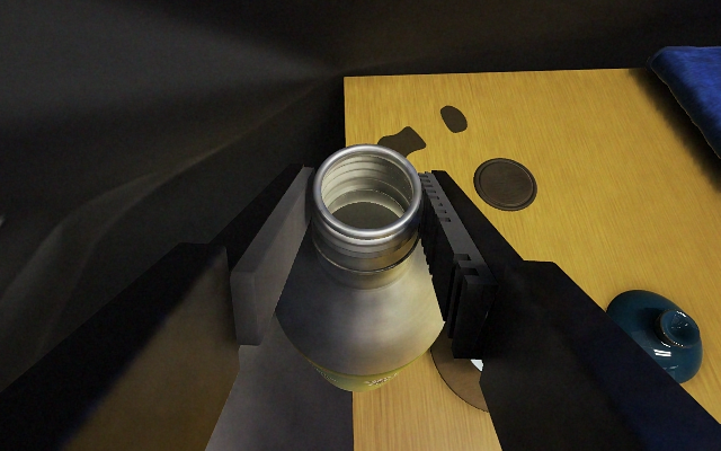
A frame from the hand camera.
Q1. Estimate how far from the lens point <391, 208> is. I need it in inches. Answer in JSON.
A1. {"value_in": 4.2}

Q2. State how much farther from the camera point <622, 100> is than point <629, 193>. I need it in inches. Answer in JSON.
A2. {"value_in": 2.1}

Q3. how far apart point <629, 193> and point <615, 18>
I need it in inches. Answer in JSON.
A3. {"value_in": 9.4}

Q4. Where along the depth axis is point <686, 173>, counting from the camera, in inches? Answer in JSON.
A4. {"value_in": 13.9}

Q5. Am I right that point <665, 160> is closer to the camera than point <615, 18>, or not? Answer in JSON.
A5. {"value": true}

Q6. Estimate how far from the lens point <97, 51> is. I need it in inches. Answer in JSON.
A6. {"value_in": 9.8}

